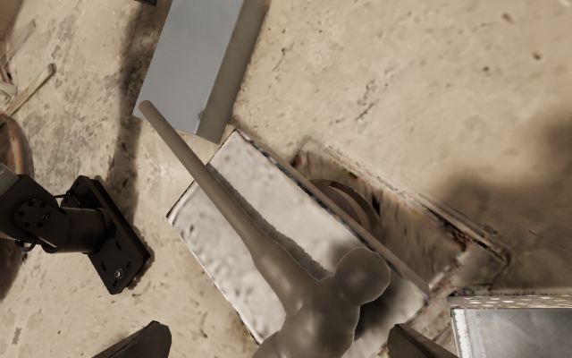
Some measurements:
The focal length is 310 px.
From the viewpoint of this photo, the hammer at (304,331) is 7.0 inches away.
The straight-line distance between the spot at pixel (197,255) and the hammer at (304,331) is 4.9 inches.
From where the picture was taken, the spot at pixel (465,298) is about 11.0 inches away.
As the crow flies, the spot at pixel (196,218) to the spot at pixel (264,188) is 2.8 inches.
The spot at pixel (197,255) appears at a camera distance of 10.4 inches.
Relative to the camera, the spot at pixel (161,331) sits at a depth of 4.1 inches.
